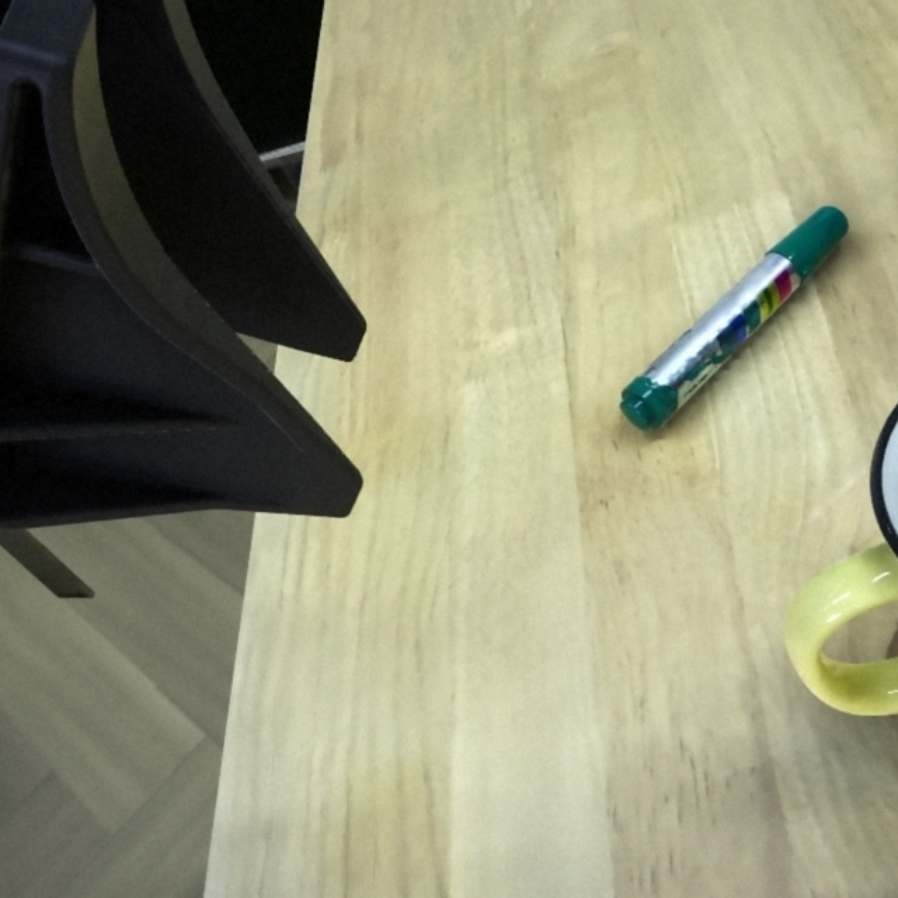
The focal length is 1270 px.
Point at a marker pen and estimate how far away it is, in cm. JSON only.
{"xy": [707, 345], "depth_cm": 46.6}
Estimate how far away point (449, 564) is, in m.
0.466
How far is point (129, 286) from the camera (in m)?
0.204
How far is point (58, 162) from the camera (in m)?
0.180
